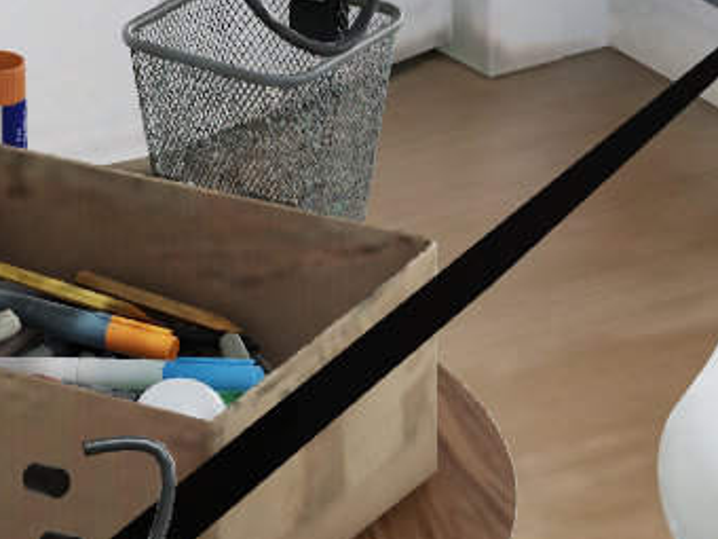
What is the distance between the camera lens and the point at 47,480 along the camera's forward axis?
197.6 centimetres

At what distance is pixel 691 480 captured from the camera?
86.37 inches

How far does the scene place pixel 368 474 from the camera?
2596 mm

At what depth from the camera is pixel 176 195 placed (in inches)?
105.36

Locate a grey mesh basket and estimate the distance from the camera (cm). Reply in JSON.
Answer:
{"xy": [150, 49], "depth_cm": 266.8}

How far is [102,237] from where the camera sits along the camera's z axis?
270.4 cm

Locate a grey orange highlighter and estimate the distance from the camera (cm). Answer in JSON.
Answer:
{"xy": [85, 322], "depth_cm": 266.8}

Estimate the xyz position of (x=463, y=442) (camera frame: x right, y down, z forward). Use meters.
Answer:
(0.046, 0.076, 2.686)

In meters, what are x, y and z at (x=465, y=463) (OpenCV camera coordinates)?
(0.046, 0.085, 2.667)

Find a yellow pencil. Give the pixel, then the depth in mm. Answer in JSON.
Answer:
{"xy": [41, 282], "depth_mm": 2696}

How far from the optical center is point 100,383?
2.624 meters

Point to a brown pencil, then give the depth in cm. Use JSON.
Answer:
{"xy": [195, 318], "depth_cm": 267.6}

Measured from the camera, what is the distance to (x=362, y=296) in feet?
8.673

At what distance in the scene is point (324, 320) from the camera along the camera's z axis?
8.722 ft
